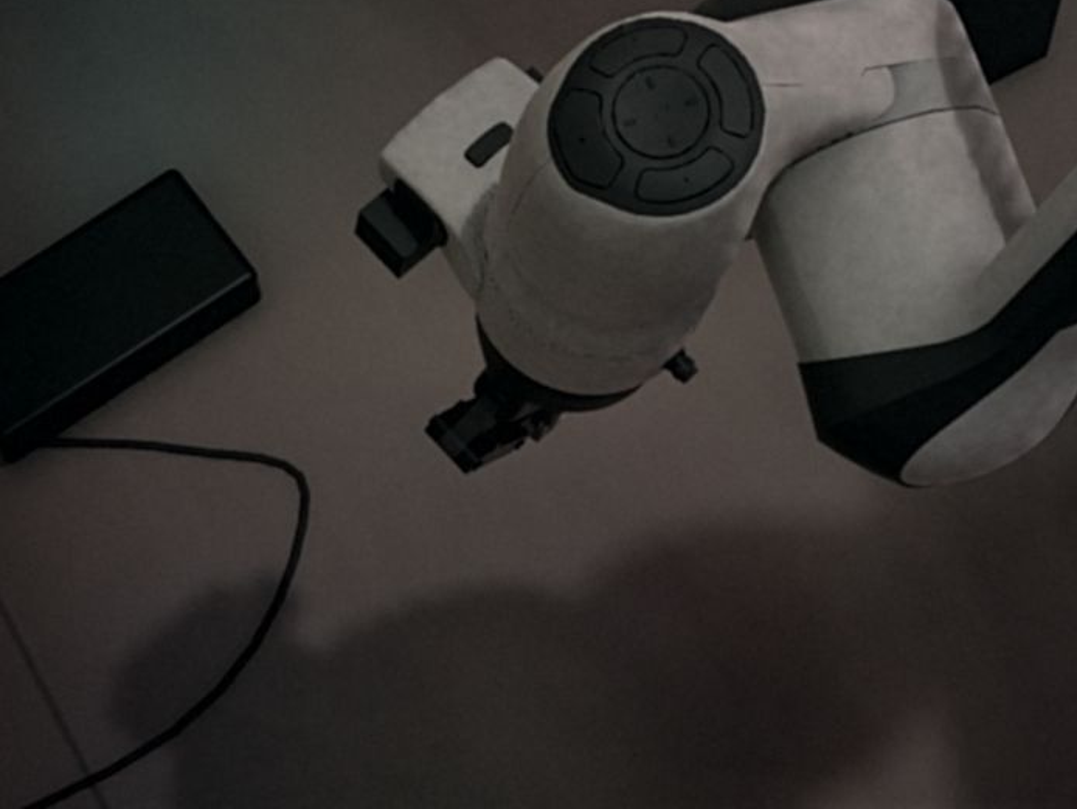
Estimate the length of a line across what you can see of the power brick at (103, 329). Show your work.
Actual size: about 9.4 cm
Edge pixels: (48, 246), (137, 381)
Size in the image = sqrt((137 - 48)^2 + (381 - 246)^2) = 162 px
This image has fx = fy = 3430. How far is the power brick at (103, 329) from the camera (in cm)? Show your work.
Distance = focal length * actual size / size in the image = 3430 * 9.4 / 162 = 199.0 cm
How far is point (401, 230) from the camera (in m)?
1.283
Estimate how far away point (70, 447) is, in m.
1.990
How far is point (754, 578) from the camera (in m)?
1.969
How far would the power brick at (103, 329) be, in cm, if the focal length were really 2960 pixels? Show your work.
Distance = focal length * actual size / size in the image = 2960 * 9.4 / 162 = 171.8 cm
